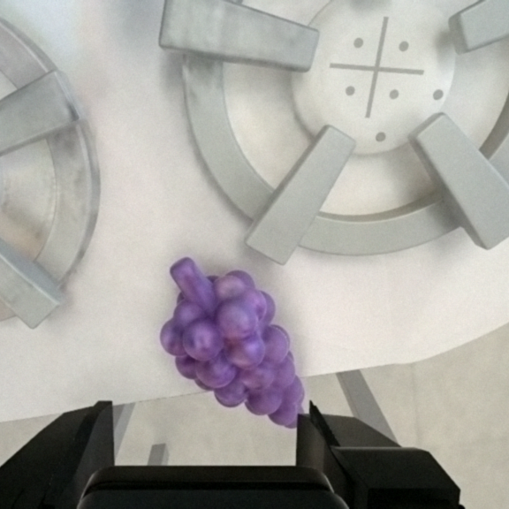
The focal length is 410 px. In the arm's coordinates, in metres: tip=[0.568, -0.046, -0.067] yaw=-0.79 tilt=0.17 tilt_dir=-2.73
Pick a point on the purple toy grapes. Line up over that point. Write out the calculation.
Purple toy grapes: pixel (208, 332)
Where the gripper would land: (212, 375)
Error right in the image ≈ -0.001 m
Error up in the image ≈ 0.017 m
Image right, in the arm's axes = (cos(yaw), sin(yaw)) = (cos(-0.79), sin(-0.79)) = (0.704, -0.710)
Image up, in the arm's axes = (-sin(yaw), cos(yaw)) = (0.710, 0.704)
Move = error right × image right + error up × image up = -0.001 × (0.704, -0.710) + 0.017 × (0.710, 0.704) = (0.011, 0.013) m
Goal = tip + move = (0.568, -0.046) + (0.011, 0.013) = (0.579, -0.033) m
Distance to move = √(0.011² + 0.013²) = 0.017 m
Lined up before moving (within 0.02 m)? 0.017 < 0.02, so yes
